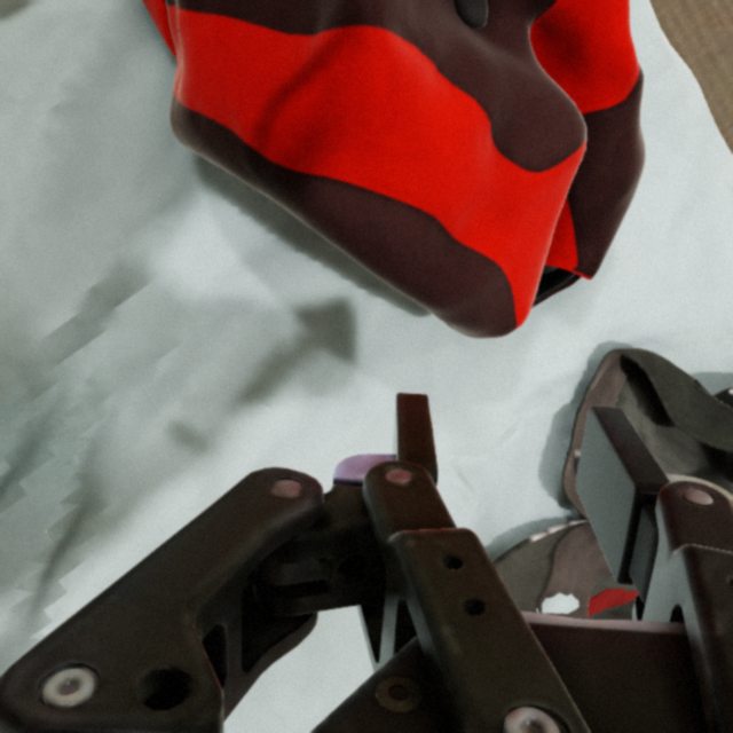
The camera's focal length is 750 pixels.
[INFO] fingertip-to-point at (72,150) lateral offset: left by 137mm
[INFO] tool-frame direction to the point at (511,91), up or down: up
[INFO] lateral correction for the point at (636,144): right
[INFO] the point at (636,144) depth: 268mm
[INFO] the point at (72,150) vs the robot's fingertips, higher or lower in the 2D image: higher
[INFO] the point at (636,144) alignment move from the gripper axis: right by 61mm / up by 56mm
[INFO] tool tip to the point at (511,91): 106mm
